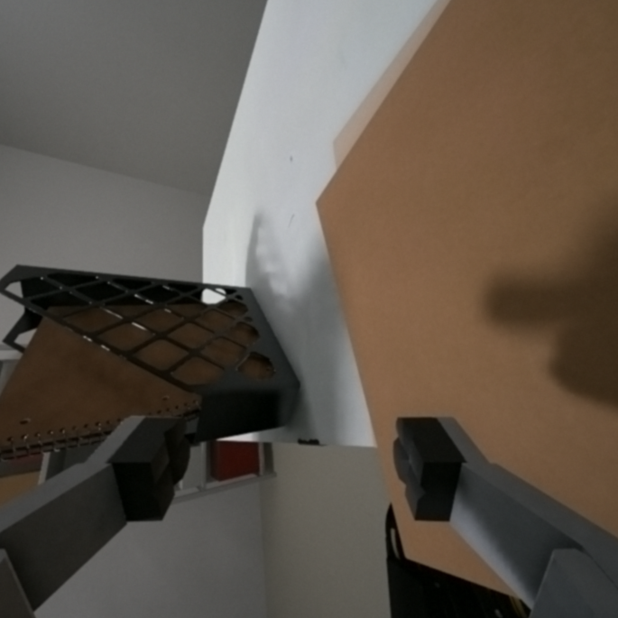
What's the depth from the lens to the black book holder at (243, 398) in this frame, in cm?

Roughly 27 cm

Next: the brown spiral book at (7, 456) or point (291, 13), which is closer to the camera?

The brown spiral book at (7, 456)

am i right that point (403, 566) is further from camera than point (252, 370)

Yep

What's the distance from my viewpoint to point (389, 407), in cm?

Roughly 17 cm

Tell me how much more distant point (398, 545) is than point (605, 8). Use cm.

Roughly 32 cm

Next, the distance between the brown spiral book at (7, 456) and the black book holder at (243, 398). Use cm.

Roughly 19 cm

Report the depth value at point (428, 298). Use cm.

Roughly 15 cm

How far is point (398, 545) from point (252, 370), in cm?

Roughly 36 cm

